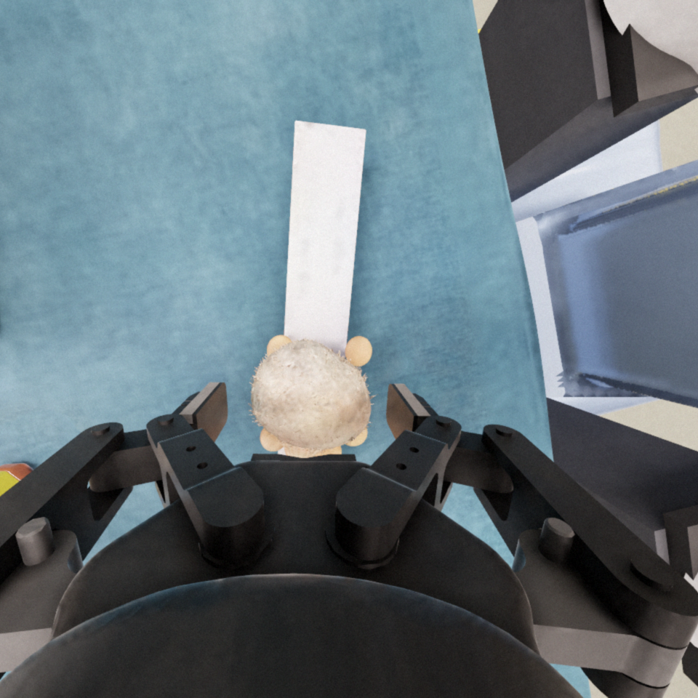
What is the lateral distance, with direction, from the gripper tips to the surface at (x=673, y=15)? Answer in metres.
right by 0.228

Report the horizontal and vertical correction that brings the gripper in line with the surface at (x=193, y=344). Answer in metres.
left by 0.092 / up by 0.009

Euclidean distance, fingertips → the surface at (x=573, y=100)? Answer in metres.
0.313

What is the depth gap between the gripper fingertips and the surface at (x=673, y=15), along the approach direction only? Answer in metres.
0.081

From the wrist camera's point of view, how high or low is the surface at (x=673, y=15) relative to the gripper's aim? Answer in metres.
up by 0.219

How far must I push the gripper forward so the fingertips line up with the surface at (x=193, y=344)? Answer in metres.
0.081

